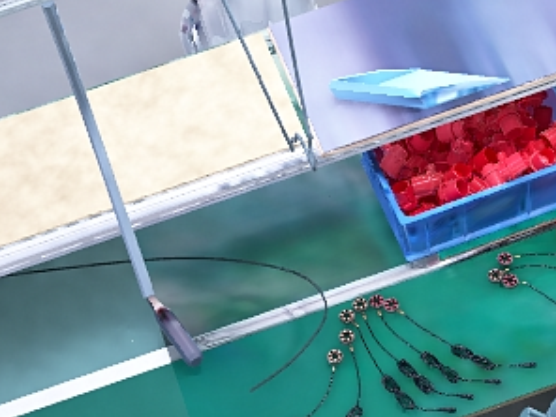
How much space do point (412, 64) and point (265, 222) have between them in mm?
669

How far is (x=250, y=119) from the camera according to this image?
421.5 cm

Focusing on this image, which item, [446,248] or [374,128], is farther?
[446,248]

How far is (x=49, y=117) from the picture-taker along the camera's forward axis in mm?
4295

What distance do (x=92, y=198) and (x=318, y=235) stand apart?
71.2 centimetres

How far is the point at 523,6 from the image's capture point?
427.8cm

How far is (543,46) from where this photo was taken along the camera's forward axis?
165.59 inches

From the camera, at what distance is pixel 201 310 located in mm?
4560

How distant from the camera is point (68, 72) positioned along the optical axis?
381.0 centimetres

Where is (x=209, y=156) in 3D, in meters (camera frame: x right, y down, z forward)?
(-0.152, -0.114, 4.170)

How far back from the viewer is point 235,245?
4657mm

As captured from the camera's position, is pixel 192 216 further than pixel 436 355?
Yes

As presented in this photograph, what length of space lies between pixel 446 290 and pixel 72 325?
909 millimetres

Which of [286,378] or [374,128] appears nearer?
[374,128]

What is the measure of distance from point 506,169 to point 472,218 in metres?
0.16

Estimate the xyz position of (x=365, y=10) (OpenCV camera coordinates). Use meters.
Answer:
(0.201, -0.456, 4.335)

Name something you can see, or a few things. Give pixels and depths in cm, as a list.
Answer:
- light blue bin (412, 92): 410.1 cm

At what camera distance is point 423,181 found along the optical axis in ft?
14.50
